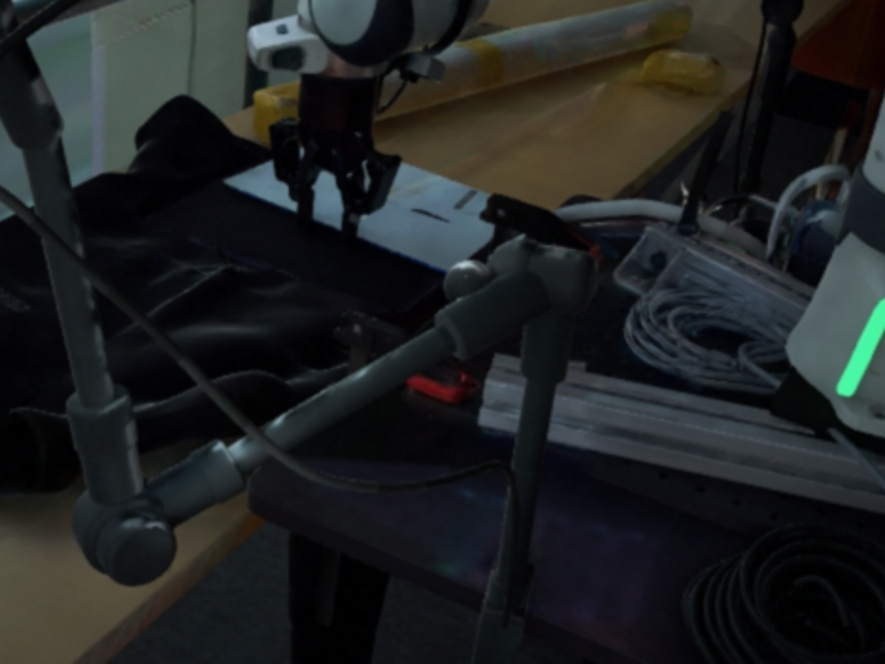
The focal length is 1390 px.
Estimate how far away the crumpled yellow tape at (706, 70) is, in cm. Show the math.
Real size: about 11.9 cm
Edges: (643, 65), (724, 82)
Apparent size = sqrt((724 - 643)^2 + (82 - 65)^2) = 83 px
Distance = focal length * real size / apparent size = 1390 * 11.9 / 83 = 199.3 cm
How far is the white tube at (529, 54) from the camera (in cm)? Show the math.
Real size: about 7.2 cm
Edges: (522, 26), (535, 75)
Apparent size = sqrt((535 - 522)^2 + (75 - 26)^2) = 51 px
Distance = focal length * real size / apparent size = 1390 * 7.2 / 51 = 196.2 cm
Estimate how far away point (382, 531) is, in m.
0.860
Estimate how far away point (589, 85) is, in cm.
194.1
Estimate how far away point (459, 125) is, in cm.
175.7
